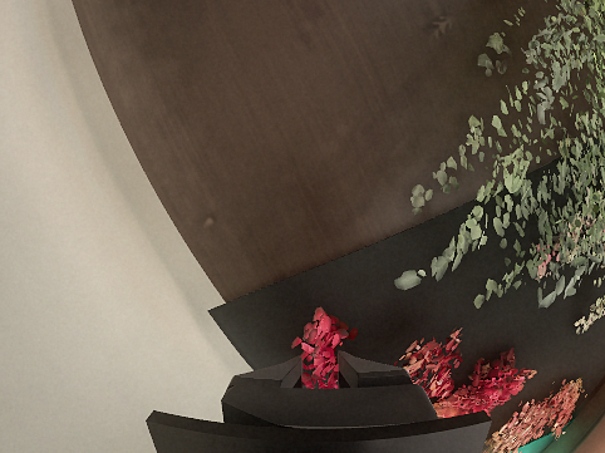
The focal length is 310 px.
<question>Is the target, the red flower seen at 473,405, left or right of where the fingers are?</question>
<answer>Right</answer>
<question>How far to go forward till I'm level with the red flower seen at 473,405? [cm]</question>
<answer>1.7 centimetres</answer>
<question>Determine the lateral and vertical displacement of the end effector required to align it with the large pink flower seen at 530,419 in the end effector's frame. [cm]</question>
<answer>Right 21.1 centimetres; down 12.1 centimetres</answer>
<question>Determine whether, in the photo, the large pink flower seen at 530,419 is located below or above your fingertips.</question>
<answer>Below</answer>
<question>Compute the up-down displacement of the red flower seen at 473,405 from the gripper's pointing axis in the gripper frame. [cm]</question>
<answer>Down 6.2 centimetres</answer>
